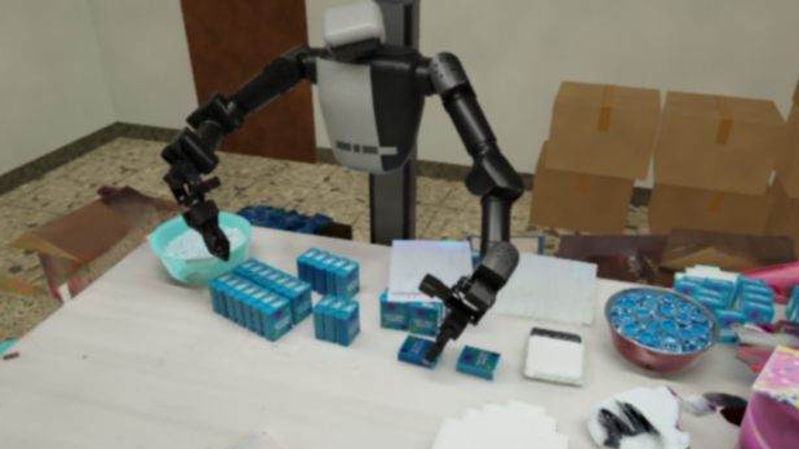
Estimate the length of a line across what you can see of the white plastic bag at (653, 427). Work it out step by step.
Physical size ~ 22.0 cm
Opposite edges: (591, 407), (690, 440)
Size in pixels = sqrt((690 - 591)**2 + (440 - 407)**2) = 104 px
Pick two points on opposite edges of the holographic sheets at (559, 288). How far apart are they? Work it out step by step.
Physical size ~ 25.1 cm
Opposite edges: (513, 283), (594, 293)
Size in pixels = sqrt((594 - 513)**2 + (293 - 283)**2) = 82 px
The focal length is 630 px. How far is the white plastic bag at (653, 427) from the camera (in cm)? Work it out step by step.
Depth = focal length * physical size / size in pixels = 630 * 22.0 / 104 = 133.3 cm
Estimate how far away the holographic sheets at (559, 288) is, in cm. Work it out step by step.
Depth = focal length * physical size / size in pixels = 630 * 25.1 / 82 = 192.8 cm
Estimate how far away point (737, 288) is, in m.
1.870
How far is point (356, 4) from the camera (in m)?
1.582
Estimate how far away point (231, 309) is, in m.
1.784
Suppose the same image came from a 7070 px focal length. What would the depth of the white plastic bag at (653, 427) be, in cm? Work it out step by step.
Depth = focal length * physical size / size in pixels = 7070 * 22.0 / 104 = 1495.6 cm
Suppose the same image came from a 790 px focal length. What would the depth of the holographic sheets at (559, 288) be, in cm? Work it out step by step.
Depth = focal length * physical size / size in pixels = 790 * 25.1 / 82 = 241.8 cm
